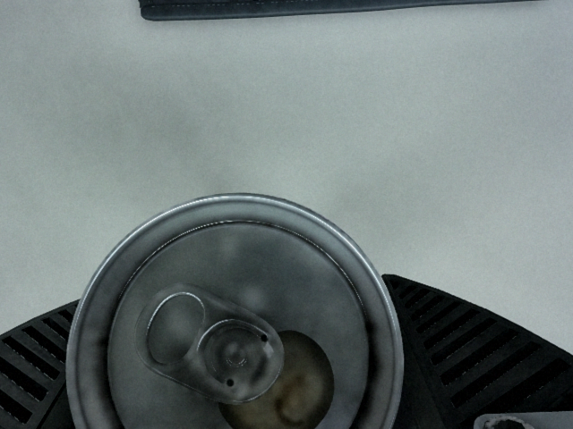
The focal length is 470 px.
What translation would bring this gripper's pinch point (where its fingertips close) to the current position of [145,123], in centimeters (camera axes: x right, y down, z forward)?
(-7.9, -8.3, 16.7)

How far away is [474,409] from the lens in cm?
7.6

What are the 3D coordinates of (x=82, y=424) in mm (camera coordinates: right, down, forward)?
(-31, 32, 73)

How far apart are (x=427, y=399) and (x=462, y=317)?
2.9 centimetres

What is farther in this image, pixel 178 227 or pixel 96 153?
pixel 96 153

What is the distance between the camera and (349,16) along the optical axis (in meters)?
0.304

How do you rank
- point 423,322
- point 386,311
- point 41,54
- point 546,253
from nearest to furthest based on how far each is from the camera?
point 386,311, point 423,322, point 546,253, point 41,54

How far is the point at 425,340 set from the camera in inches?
3.71

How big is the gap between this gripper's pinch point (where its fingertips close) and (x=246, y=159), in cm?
17.4

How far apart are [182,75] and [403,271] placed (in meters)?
0.182

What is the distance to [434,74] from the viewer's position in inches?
11.73

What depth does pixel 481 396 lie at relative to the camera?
0.079 meters

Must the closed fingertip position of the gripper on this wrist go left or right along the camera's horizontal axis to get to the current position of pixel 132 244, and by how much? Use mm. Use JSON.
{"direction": "left", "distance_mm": 17}

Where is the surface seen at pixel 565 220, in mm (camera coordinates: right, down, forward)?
(165, 3, 283)

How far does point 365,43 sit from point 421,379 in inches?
10.21

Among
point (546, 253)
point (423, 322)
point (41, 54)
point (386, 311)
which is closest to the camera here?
point (386, 311)

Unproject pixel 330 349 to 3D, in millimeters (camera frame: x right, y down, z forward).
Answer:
(7, 22, 78)

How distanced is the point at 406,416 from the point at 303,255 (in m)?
0.032

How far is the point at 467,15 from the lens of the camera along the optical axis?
30.4cm

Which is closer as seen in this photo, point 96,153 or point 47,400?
point 47,400

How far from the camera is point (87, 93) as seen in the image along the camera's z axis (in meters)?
0.296

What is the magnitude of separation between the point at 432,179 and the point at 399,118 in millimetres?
43

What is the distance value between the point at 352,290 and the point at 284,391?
0.067ft

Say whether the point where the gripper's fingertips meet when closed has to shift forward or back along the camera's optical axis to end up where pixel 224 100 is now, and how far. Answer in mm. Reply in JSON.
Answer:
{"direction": "forward", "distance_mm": 169}

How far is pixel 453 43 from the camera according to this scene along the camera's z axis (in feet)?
0.989

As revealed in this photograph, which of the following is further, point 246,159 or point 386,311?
point 246,159

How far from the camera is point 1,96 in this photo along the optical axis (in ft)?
0.971
